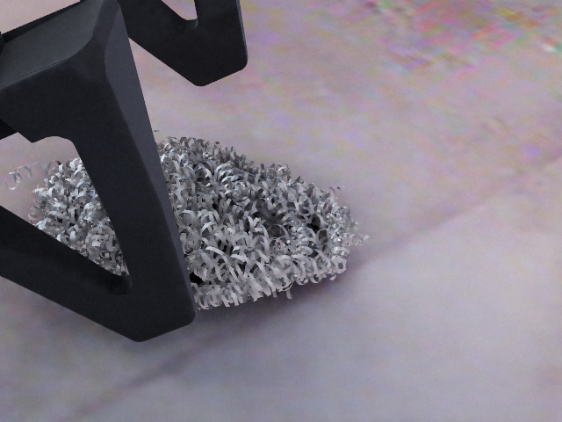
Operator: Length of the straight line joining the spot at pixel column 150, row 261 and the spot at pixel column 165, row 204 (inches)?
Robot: 0.5 in
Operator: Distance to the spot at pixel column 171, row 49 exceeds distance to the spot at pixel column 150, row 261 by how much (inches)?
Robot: 3.4 in
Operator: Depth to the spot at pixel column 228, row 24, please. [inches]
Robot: 16.6 in
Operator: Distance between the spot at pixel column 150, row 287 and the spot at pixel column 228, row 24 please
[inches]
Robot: 3.8 in
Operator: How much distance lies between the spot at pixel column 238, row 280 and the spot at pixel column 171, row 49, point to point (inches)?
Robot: 3.0 in
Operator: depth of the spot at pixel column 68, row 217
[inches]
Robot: 15.4 in
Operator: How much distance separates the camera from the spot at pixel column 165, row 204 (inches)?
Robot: 13.2 in
